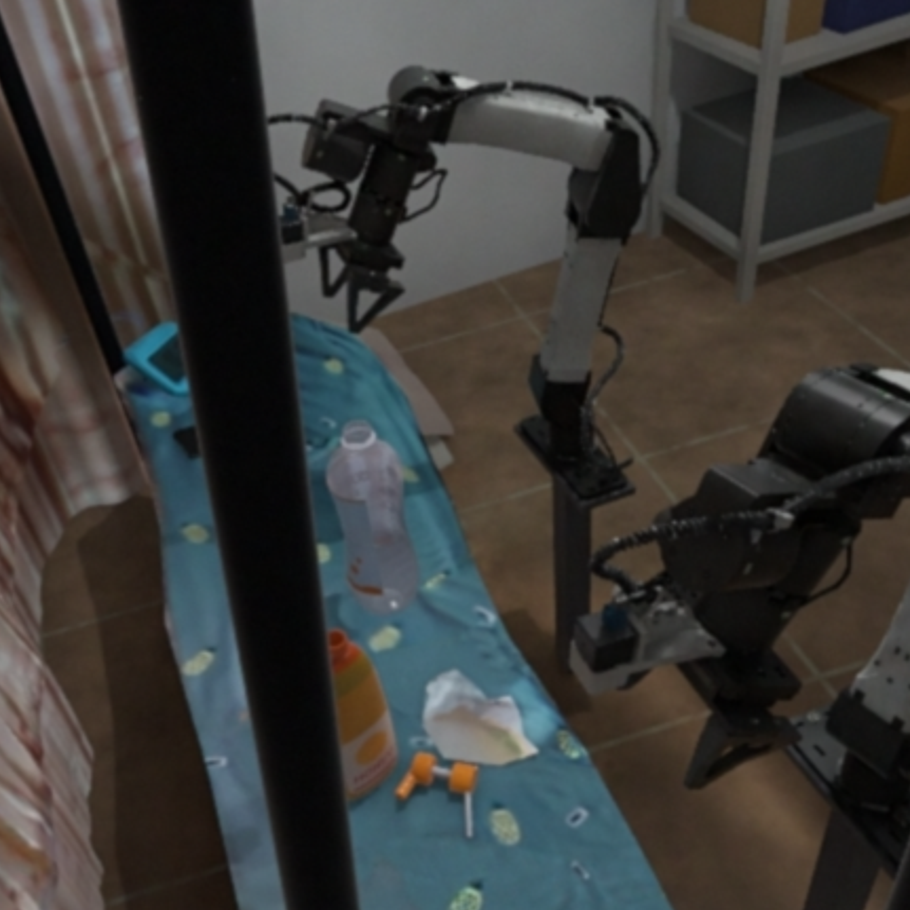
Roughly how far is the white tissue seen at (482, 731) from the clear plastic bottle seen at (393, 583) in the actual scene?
0.21 m
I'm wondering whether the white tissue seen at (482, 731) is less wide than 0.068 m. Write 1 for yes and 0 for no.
0
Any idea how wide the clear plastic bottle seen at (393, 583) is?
0.07 m
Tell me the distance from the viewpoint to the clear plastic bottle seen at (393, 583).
1.26 m
